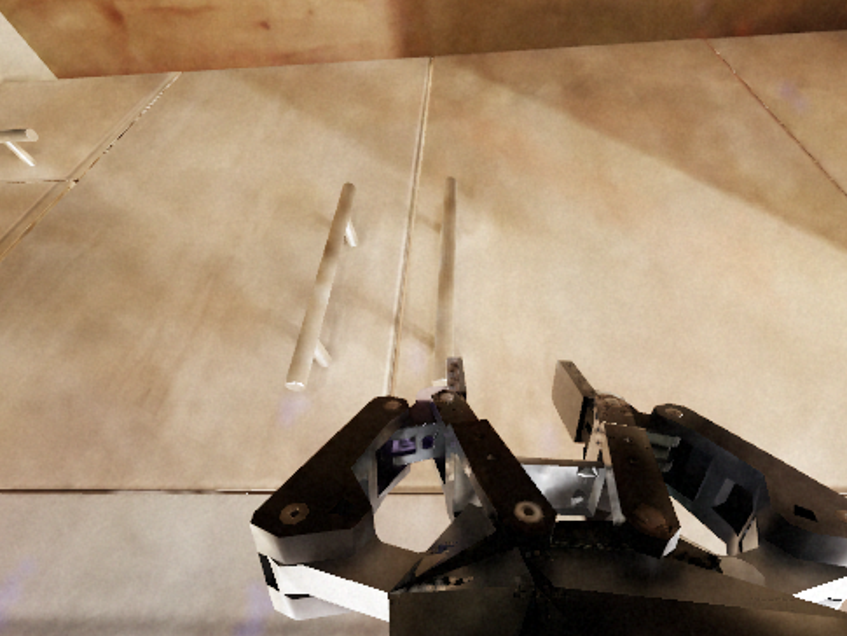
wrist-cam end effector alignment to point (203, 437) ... 19 centimetres left / 6 centimetres down.
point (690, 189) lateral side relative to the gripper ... Right.
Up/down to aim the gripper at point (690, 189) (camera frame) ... Up.
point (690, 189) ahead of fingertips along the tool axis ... 22 centimetres.
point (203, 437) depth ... 23 centimetres.
